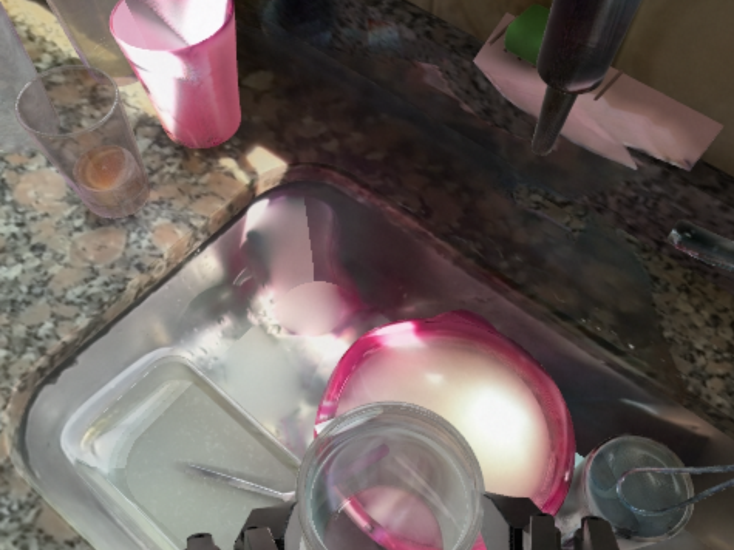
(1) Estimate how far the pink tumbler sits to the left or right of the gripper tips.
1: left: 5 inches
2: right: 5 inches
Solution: 1: left: 5 inches
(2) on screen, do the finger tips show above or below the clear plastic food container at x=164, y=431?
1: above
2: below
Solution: 2: below
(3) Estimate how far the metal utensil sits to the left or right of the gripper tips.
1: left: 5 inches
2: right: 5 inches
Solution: 1: left: 5 inches
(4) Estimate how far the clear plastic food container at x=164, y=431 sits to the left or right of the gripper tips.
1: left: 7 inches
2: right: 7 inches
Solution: 1: left: 7 inches
